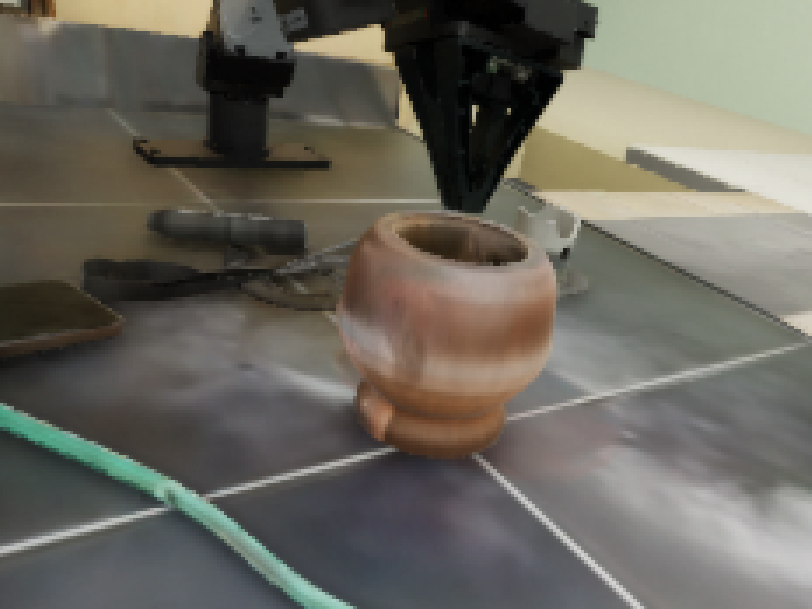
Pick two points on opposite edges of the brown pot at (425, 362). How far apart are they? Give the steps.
Actual span: about 11.2 cm
Edge pixels: (336, 314), (548, 356)
Apparent span = sqrt((548 - 336)^2 + (356 - 314)^2) = 216 px
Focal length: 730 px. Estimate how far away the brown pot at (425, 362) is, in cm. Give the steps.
Depth = focal length * actual span / apparent span = 730 * 11.2 / 216 = 37.9 cm
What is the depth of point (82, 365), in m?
0.405
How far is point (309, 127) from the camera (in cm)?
103.3
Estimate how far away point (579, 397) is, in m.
0.490
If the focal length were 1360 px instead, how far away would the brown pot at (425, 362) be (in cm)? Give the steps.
Depth = focal length * actual span / apparent span = 1360 * 11.2 / 216 = 70.5 cm
